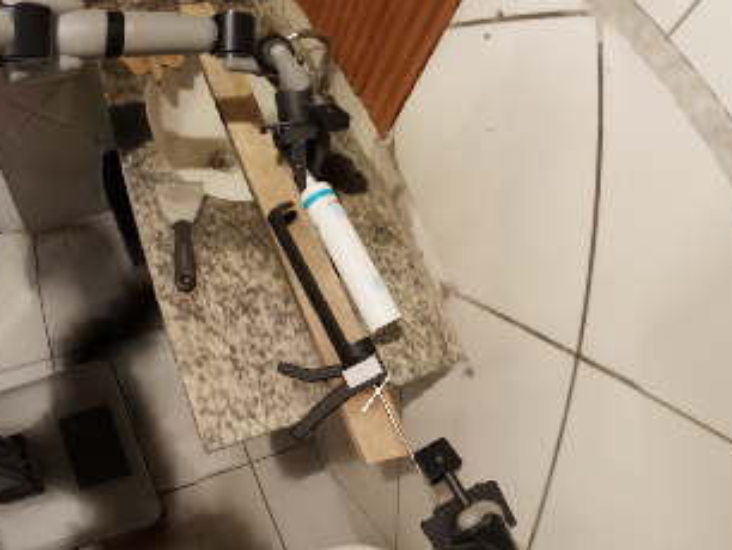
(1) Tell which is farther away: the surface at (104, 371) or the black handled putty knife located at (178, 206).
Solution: the surface at (104, 371)
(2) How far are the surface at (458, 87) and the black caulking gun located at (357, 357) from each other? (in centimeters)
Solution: around 38.9 centimeters
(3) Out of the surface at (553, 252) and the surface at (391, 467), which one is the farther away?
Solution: the surface at (391, 467)
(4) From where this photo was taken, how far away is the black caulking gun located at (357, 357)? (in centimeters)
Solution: around 65.2 centimeters
